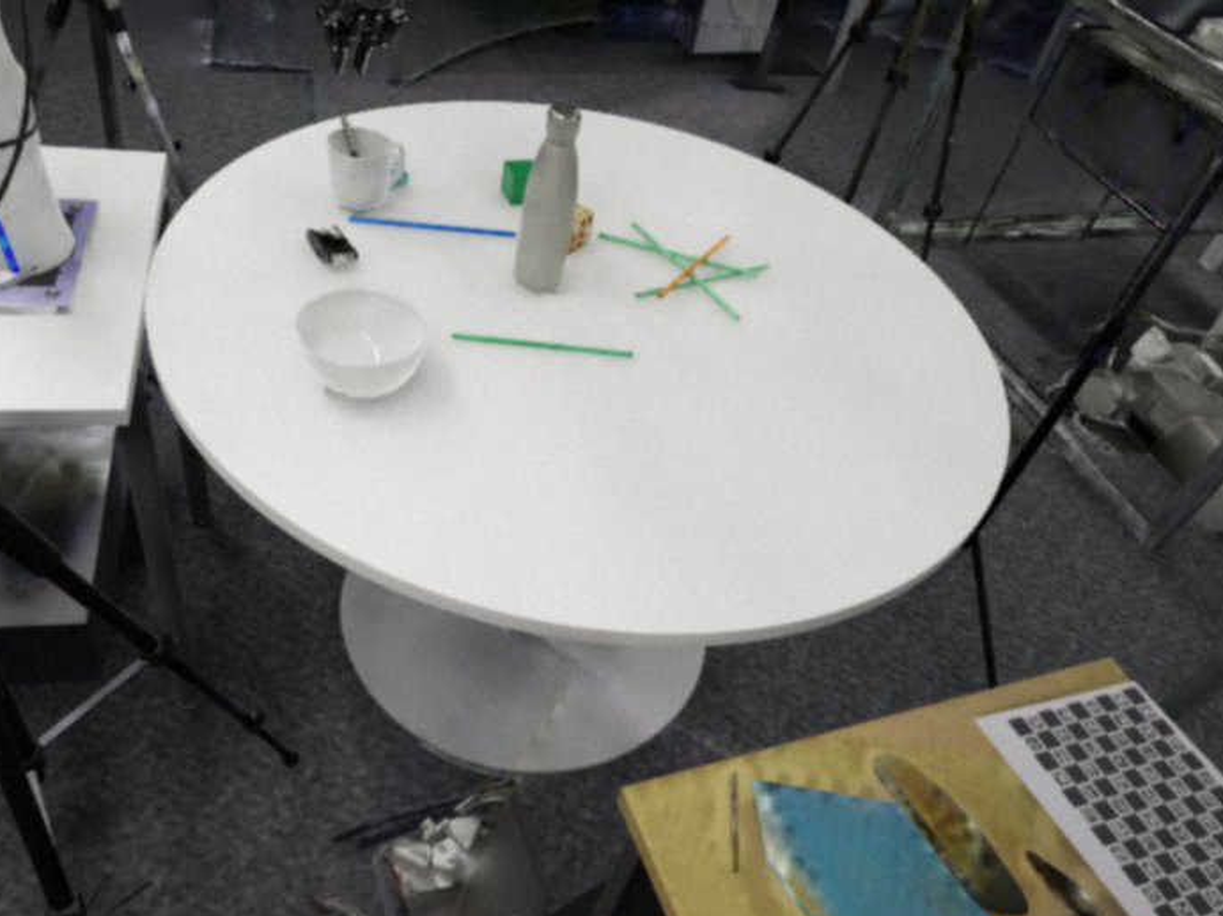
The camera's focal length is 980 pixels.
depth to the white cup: 4.6 feet
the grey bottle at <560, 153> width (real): 0.2 feet
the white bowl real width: 0.5 feet
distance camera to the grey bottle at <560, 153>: 4.1 feet
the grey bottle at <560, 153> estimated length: 0.7 feet
